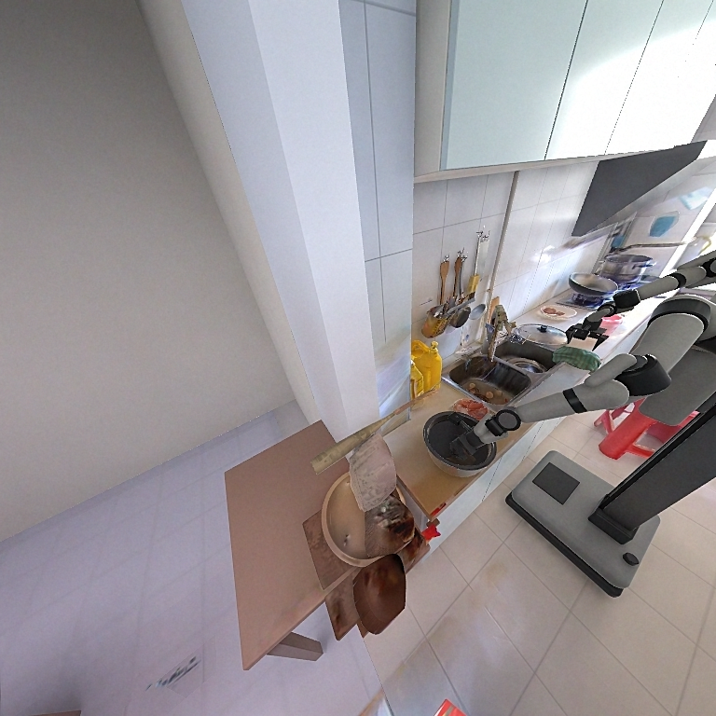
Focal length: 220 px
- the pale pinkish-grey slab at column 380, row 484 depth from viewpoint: 67 centimeters
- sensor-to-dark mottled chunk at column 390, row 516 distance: 72 centimeters
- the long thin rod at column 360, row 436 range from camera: 70 centimeters
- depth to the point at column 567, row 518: 112 centimeters
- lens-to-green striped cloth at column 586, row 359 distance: 120 centimeters
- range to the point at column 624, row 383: 51 centimeters
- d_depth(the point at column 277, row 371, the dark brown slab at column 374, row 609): 156 centimeters
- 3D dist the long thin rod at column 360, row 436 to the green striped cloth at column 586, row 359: 137 centimeters
